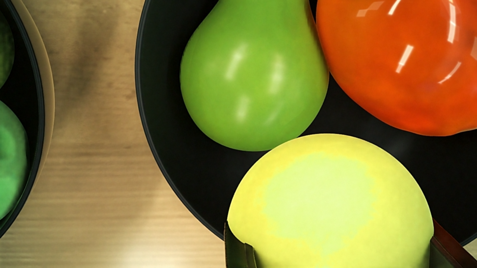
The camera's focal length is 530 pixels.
In the picture from the camera on the wrist, what's the up/down difference between the green fruit at x=239, y=73 and the gripper's direction line? Answer in a sentence.
To line the gripper up with the green fruit at x=239, y=73 in its own frame, it must move 46 millimeters up.
What distance along the pointing axis separates the jaws from the green fruit at x=239, y=73? Answer in a sentence.
The gripper's remaining advance to be level with the green fruit at x=239, y=73 is 55 millimeters.
Give the lateral move that would center the gripper on the green fruit at x=239, y=73. Answer in a sentence.
The left/right displacement of the green fruit at x=239, y=73 relative to the tool tip is 22 millimeters left.
